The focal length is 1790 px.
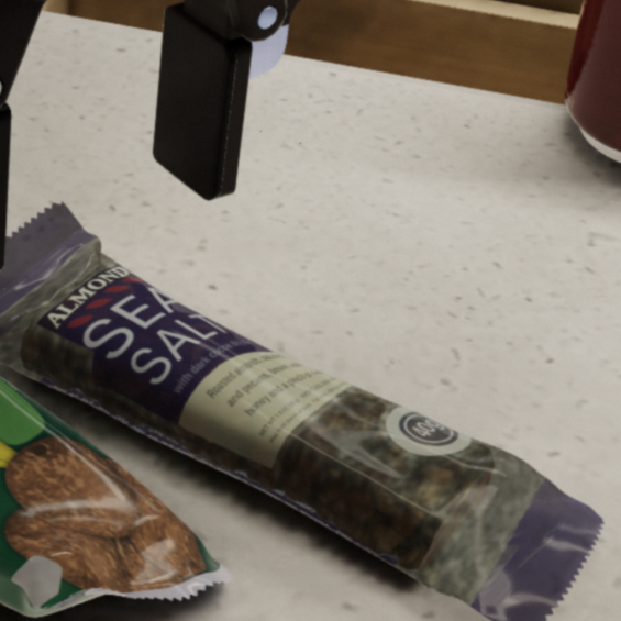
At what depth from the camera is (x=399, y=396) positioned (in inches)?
16.93

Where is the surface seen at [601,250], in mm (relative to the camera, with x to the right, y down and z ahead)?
(79, -16, 487)

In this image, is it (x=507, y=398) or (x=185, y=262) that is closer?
(x=507, y=398)

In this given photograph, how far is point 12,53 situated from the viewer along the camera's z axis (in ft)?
1.049

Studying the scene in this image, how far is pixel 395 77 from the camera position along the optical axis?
0.553 metres

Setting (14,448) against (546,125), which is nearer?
(14,448)

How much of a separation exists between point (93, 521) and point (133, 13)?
44.3 cm

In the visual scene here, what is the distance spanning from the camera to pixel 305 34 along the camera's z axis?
75.5 centimetres

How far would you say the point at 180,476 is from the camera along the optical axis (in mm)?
401

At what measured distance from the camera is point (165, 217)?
18.96 inches

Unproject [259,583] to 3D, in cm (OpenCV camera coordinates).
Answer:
(-1.1, 5.7, 37.6)

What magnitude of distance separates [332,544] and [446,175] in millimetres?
156

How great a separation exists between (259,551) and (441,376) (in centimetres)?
7.7

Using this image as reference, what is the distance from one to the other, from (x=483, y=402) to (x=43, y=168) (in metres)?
0.146

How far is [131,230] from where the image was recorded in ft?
1.559

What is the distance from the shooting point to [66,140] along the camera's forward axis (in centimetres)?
50.8

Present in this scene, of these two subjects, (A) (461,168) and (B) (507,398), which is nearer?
(B) (507,398)

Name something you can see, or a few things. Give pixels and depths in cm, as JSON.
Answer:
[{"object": "purple snack bar", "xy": [52, 335], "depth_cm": 41.2}]
